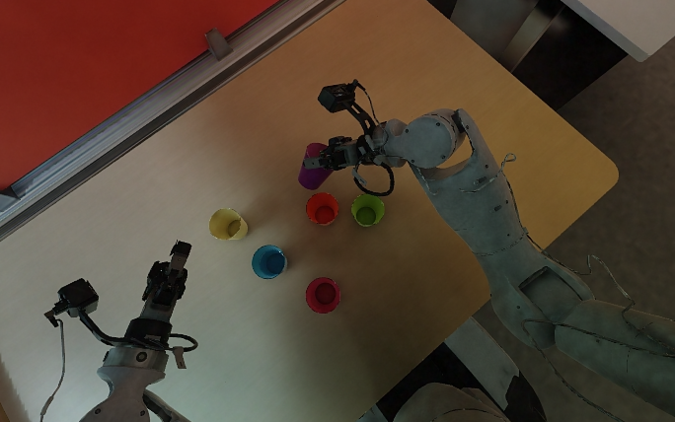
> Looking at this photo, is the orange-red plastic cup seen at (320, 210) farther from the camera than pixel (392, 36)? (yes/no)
No
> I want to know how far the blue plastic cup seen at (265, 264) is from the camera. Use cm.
68.7cm
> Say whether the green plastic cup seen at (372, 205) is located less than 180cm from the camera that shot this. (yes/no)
Yes
